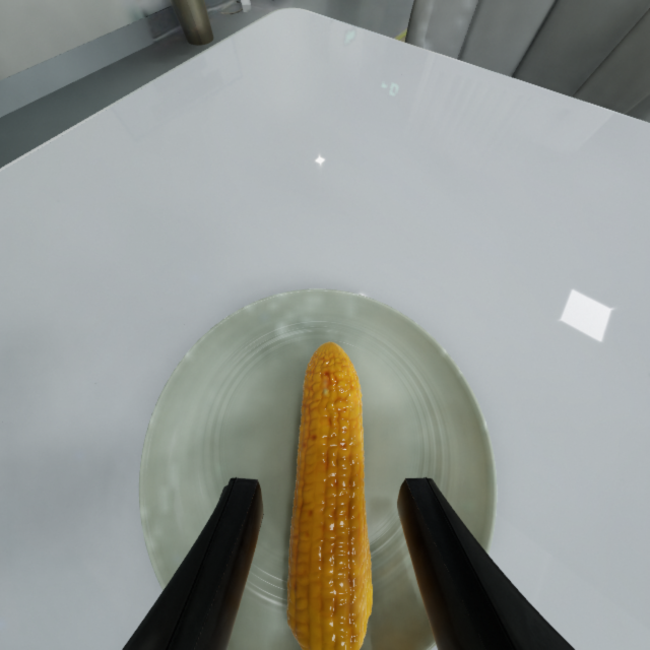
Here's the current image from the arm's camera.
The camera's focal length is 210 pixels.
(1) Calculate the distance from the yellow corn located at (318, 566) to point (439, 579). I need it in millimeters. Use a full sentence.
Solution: As the crow flies, the yellow corn located at (318, 566) to point (439, 579) is 47 mm.
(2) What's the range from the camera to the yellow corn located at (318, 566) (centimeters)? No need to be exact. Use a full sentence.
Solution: The distance from the camera to the yellow corn located at (318, 566) is 8 cm.
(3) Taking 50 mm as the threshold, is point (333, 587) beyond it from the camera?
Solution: yes
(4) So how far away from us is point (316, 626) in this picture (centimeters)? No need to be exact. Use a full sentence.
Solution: From the lens, point (316, 626) is about 8 cm away.
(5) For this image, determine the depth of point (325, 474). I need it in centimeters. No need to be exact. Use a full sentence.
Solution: The camera sees point (325, 474) at a depth of 10 cm.
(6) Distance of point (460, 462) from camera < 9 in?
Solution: yes
